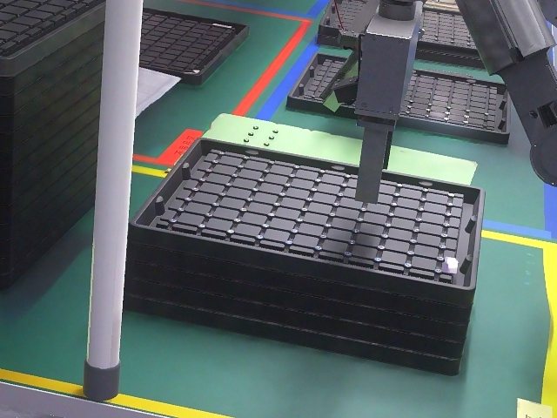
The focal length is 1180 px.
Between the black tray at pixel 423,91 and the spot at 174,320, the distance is 0.94 m.
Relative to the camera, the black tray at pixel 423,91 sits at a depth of 2.07 m.
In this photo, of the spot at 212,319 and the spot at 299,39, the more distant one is the spot at 299,39.
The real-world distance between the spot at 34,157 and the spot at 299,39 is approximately 1.15 m.
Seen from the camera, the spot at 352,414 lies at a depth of 1.15 m.
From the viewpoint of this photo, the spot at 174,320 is 1.27 m away.
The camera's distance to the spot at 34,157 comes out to 1.29 m.
